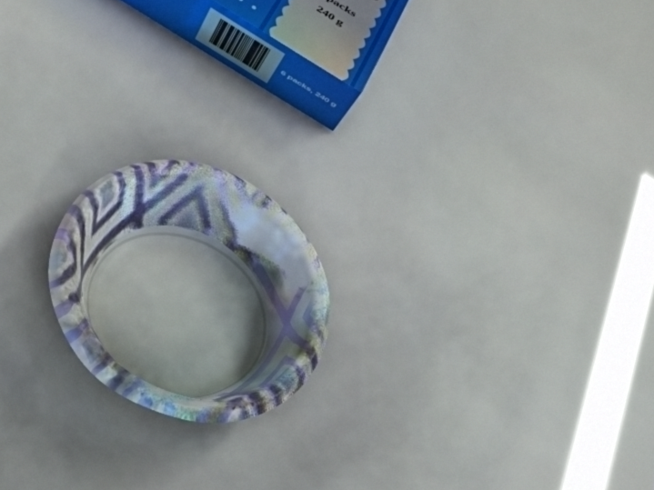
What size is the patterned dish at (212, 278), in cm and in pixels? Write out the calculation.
Real size ≈ 14.9 cm
Edge pixels: (59, 225), (321, 356)
Apparent size = √((321 - 59)² + (356 - 225)²) = 293 px
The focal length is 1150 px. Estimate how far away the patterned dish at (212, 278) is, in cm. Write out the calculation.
Distance from the camera = focal length · real size / apparent size = 1150 · 14.9 / 293 = 58.5 cm
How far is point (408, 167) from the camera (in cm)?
71.4
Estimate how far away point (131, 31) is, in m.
0.688
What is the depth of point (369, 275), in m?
0.669
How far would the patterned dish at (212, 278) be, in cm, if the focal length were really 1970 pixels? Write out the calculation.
Distance from the camera = focal length · real size / apparent size = 1970 · 14.9 / 293 = 100.2 cm
